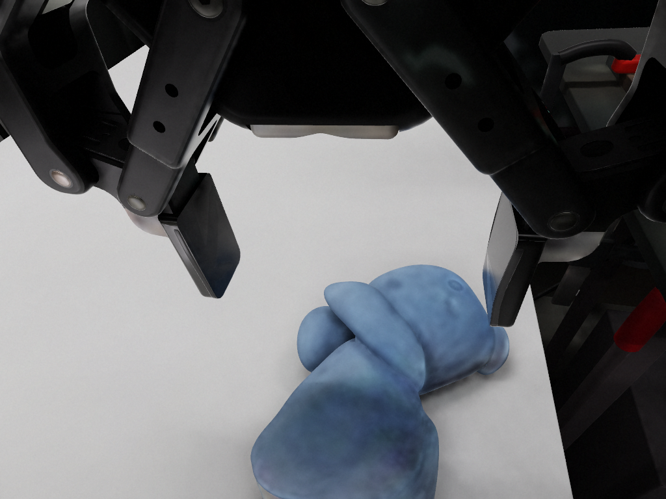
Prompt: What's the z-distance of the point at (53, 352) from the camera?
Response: 10.0 inches

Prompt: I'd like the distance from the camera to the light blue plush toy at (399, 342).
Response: 6.8 inches

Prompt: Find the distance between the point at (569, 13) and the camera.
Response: 38.6 inches

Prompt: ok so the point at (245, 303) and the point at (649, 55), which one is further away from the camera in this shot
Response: the point at (245, 303)

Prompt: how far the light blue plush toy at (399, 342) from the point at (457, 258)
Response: 5.0 inches

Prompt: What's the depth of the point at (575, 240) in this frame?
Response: 3.4 inches

